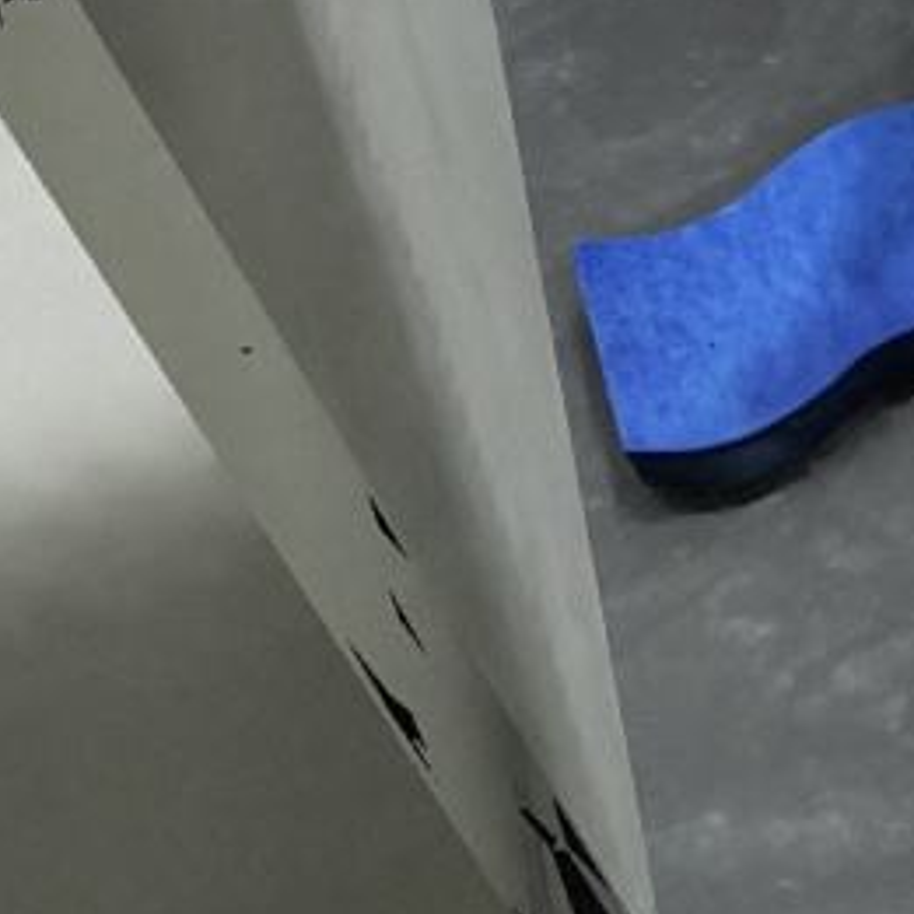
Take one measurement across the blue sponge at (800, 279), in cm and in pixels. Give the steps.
Real span ≈ 6.8 cm
Edges: (757, 182), (859, 409)
Span in the image = sqrt((859 - 757)^2 + (409 - 182)^2) = 249 px
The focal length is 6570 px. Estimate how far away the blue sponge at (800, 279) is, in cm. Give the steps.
Distance = focal length * real span / span in the image = 6570 * 6.8 / 249 = 179.4 cm
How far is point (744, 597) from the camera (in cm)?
169.8
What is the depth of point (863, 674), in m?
1.68
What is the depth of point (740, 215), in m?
1.72
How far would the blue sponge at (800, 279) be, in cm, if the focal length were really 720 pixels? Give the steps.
Distance = focal length * real span / span in the image = 720 * 6.8 / 249 = 19.7 cm
